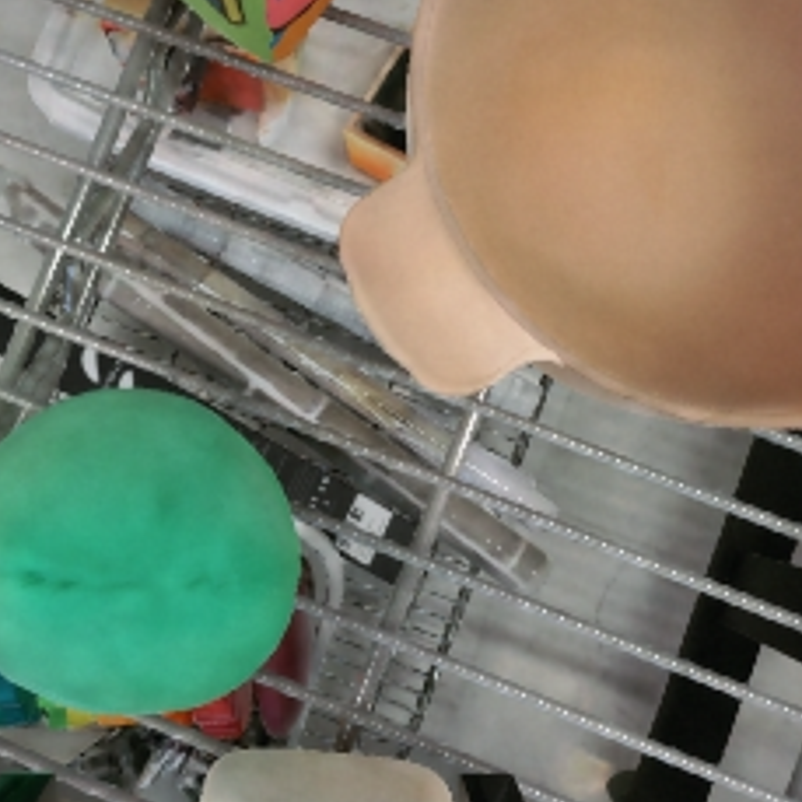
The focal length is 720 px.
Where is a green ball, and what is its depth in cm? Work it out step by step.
Location: (159, 548)
Edges: (122, 388), (122, 714)
Apparent size = 714 - 388 = 326 px
Actual size ≈ 6.1 cm
Distance = focal length * actual size / apparent size = 720 * 6.1 / 326 = 13.5 cm
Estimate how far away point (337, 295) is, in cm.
71.5
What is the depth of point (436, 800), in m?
0.15
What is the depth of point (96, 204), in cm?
19.5
